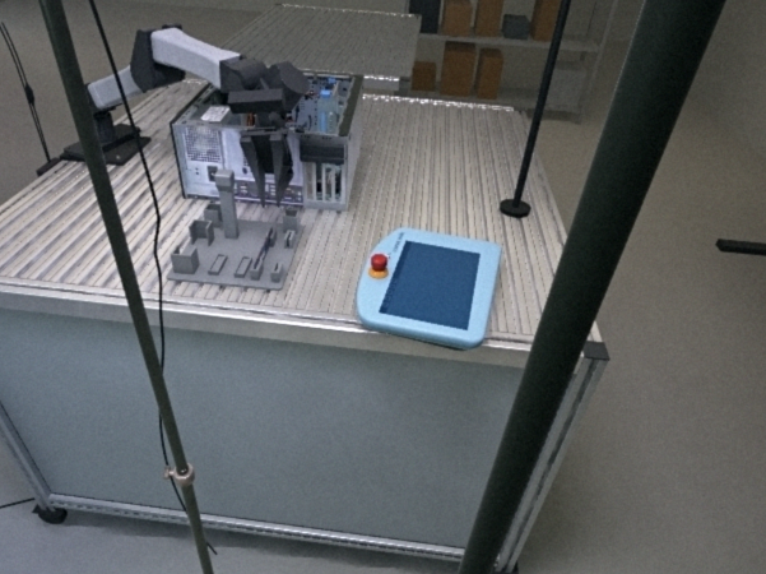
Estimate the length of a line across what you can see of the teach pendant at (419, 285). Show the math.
True size ~ 22.4 cm
Endpoints: (362, 273), (491, 300)
Size in pixels = sqrt((491 - 362)**2 + (300 - 273)**2) = 132 px
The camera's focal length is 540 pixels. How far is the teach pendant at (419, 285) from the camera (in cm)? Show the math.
Distance from the camera = focal length * true size / size in pixels = 540 * 22.4 / 132 = 91.6 cm
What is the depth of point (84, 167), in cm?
129.0
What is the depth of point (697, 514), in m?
1.568
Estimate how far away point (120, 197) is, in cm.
119.4
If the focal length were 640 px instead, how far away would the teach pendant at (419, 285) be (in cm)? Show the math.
Distance from the camera = focal length * true size / size in pixels = 640 * 22.4 / 132 = 108.6 cm
